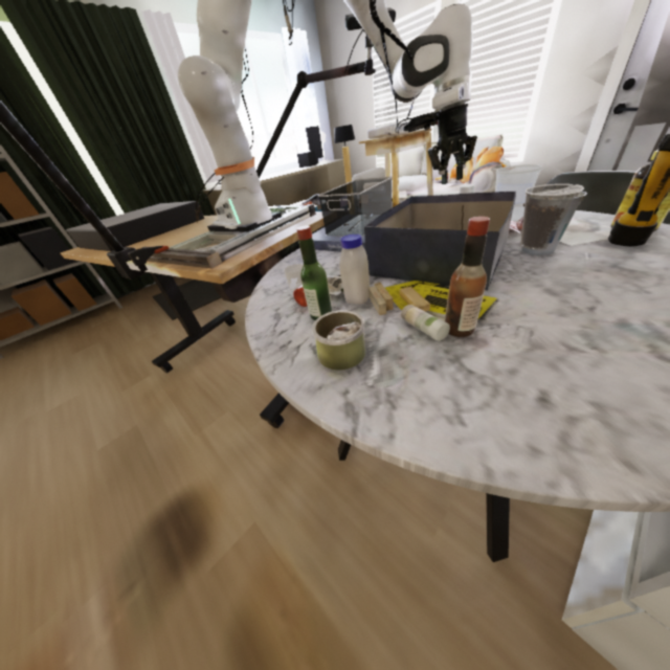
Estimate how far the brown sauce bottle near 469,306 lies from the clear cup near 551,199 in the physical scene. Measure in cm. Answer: 36.3 centimetres
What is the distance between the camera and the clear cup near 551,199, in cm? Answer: 52.4 centimetres
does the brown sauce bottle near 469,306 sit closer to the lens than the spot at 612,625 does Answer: Yes
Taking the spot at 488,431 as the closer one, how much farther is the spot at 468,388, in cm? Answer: 5.0 centimetres
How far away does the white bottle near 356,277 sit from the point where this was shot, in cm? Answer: 50.3 centimetres
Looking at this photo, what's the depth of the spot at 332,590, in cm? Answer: 75.0 centimetres
